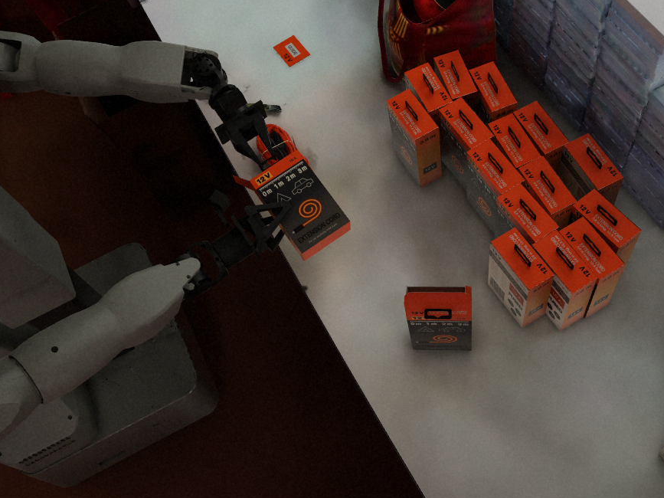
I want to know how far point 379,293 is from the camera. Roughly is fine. about 142 centimetres
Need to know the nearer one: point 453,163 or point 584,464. point 584,464
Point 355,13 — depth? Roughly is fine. about 173 centimetres
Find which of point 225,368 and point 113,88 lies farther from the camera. point 225,368
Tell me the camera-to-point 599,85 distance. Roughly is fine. about 134 centimetres
